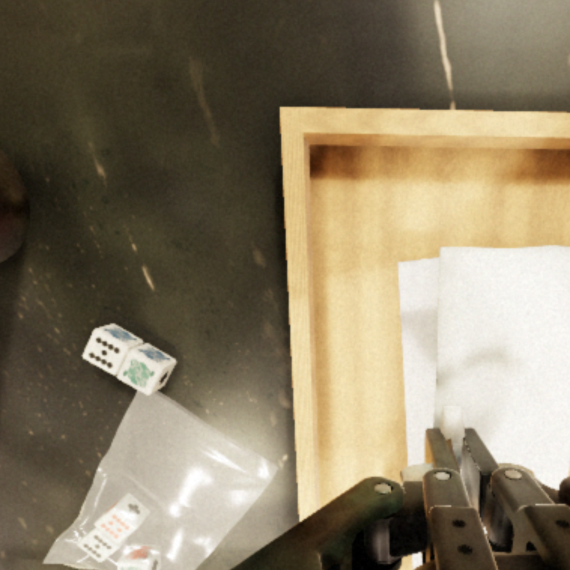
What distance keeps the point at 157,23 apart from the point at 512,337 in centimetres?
18.5

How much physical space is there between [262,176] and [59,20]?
92 millimetres

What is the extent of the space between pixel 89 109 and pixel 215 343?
0.344 ft

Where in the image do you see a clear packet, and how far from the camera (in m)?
(173, 471), 0.209 m

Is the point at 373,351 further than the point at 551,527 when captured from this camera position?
Yes

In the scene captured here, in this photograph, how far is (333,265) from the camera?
19.5 cm

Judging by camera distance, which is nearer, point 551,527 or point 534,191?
point 551,527

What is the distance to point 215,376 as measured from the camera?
0.22 metres

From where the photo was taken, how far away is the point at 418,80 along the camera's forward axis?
19.4 cm

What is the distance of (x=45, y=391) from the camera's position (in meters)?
0.23

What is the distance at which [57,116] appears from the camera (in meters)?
0.22

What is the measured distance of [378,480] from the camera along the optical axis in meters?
0.11

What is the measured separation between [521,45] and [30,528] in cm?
33.2

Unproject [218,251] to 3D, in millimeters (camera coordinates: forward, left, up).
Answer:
(213, 26, 10)

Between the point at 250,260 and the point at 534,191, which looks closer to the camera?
the point at 534,191

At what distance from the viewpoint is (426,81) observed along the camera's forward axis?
0.635 feet

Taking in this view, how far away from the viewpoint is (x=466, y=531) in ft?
0.26

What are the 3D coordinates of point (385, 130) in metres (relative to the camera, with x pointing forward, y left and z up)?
(0.173, -0.040, 0.053)
